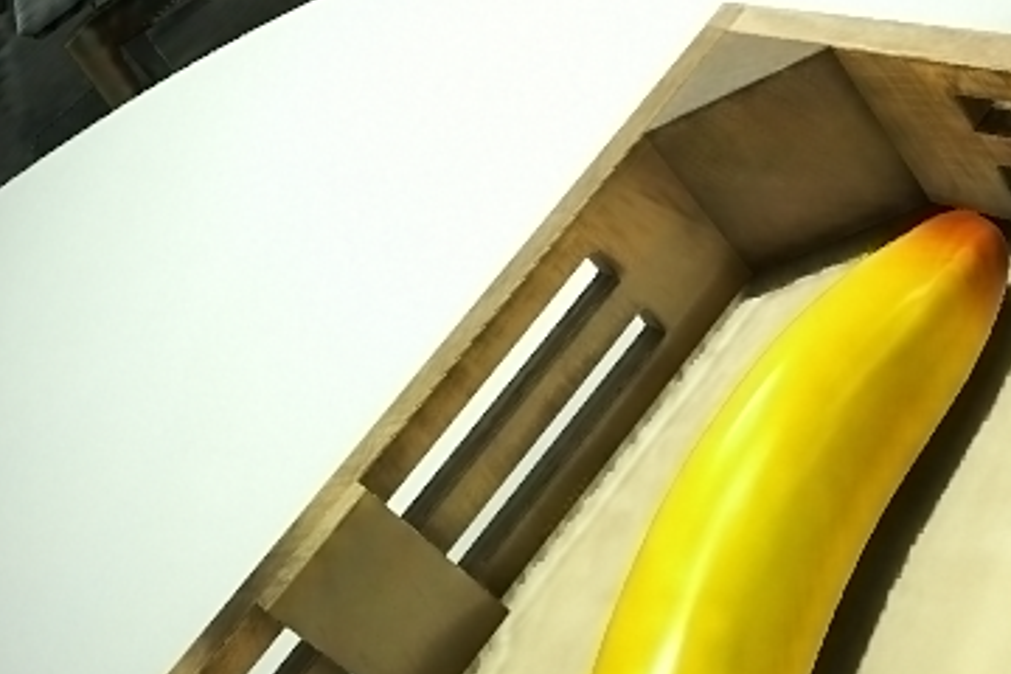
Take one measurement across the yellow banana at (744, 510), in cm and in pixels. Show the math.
Real span: about 3.6 cm
Edges: (674, 480), (859, 560)
Span in pixels = sqrt((859 - 674)^2 + (560 - 480)^2) = 202 px
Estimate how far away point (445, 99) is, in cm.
51.2
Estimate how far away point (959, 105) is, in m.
0.296
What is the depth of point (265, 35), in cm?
64.1
